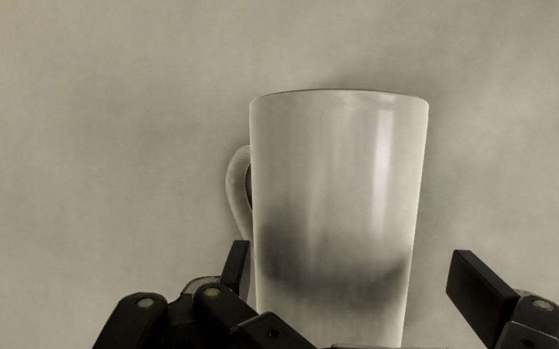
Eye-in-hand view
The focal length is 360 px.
1. In this picture, how far from the camera is the surface at 103,199 in centimeters?
Its depth is about 27.1 centimeters.
2. camera distance: the surface at 226,220 less than the white cup near 332,182? Write 1 for yes and 0 for no.
0
3. Find the distance between the surface at 544,83 and the camera. I need it in centimeters.
The camera is 18.9 centimeters from the surface at 544,83.
4. For my depth test, please say which of the surface at 210,301 and the surface at 380,0 is the farther object.
The farther one is the surface at 380,0.
5. What's the range from the camera to the surface at 105,219 in centimeters?
About 27.0 centimeters.
